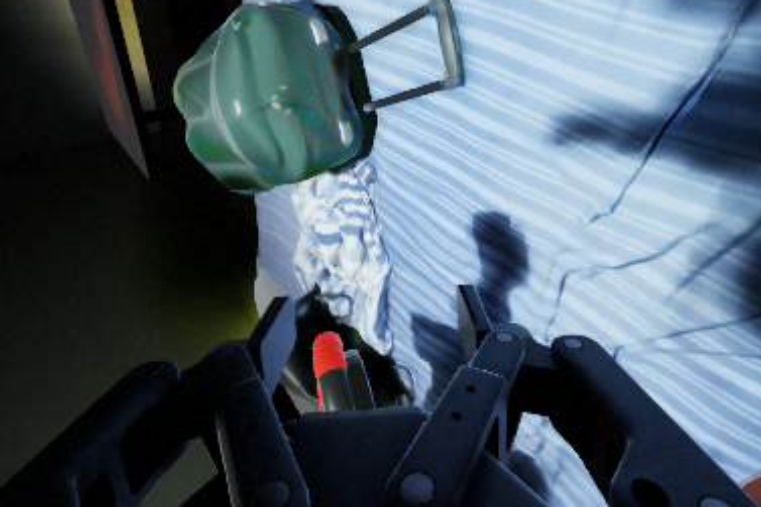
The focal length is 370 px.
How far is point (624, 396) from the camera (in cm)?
8.7
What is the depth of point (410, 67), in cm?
58.4
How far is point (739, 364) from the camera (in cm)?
39.8
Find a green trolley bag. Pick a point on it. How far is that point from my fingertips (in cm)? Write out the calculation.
Where the fingertips would meet: at (376, 304), depth ≈ 16.7 cm
Green trolley bag: at (273, 67), depth ≈ 57.3 cm
Ahead = object depth − fingertip depth = 57.3 − 16.7 = 40.6 cm
Right of the fingertips ≈ -18.9 cm
Down from the fingertips ≈ -25.0 cm
Straight-line distance = √(ahead² + right² + down²) = √(40.6² + (-18.9)² + (-25.0)²) = 51.3 cm
